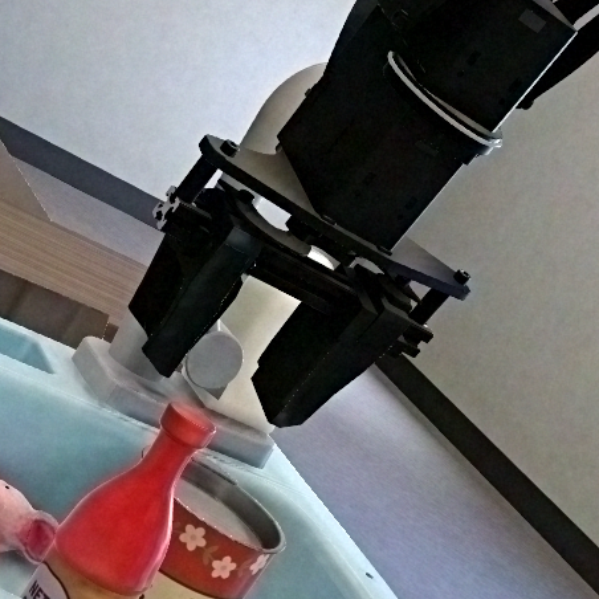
1. What depth does the camera see the spot at pixel column 411, row 320 at in centimetres?
49.1 cm
2. What depth does the camera see the spot at pixel column 375, row 129 at in centimetres?
44.1 cm
3. What depth does the camera see the spot at pixel column 334, row 215 at in centimetres?
45.0 cm
